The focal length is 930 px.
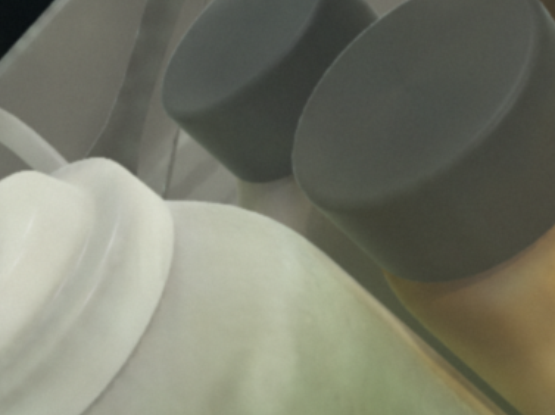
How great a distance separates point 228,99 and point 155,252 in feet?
0.166

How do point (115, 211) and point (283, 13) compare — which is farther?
point (283, 13)

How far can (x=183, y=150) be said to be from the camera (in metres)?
0.527

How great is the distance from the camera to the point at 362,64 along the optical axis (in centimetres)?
15.7

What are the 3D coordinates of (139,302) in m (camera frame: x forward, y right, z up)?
(0.131, -0.019, -0.013)

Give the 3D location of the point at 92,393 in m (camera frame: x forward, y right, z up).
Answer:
(0.129, -0.026, -0.026)

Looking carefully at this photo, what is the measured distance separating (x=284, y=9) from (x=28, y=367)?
91 millimetres

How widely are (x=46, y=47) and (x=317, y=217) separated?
0.352 meters

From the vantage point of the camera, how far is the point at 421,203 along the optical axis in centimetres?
13.0

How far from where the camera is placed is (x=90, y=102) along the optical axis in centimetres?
51.9

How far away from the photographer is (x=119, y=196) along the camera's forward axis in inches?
5.42

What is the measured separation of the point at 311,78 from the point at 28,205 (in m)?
0.065

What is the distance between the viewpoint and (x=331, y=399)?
0.461ft

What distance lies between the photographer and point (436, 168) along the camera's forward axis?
0.419 ft

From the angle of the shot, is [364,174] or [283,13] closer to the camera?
[364,174]

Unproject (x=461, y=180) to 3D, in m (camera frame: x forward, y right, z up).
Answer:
(0.128, 0.025, 0.004)

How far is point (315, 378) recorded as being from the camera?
0.139m

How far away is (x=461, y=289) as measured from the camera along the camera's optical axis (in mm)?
145

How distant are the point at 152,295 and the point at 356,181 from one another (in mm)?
34
